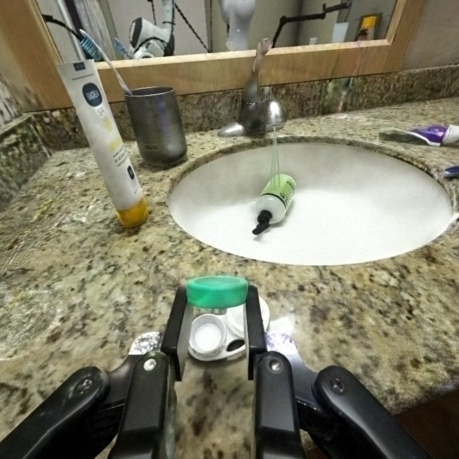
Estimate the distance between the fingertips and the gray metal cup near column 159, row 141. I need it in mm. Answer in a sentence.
The Euclidean distance from the gripper fingertips to the gray metal cup near column 159, row 141 is 312 mm.

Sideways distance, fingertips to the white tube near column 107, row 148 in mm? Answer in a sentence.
The lateral move that lines the hand up with the white tube near column 107, row 148 is 108 mm to the left.

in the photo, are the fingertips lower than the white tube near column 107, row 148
Yes.

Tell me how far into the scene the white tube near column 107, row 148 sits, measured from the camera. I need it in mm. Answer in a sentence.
The camera is separated from the white tube near column 107, row 148 by 203 mm.

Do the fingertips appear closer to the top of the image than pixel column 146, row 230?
No.

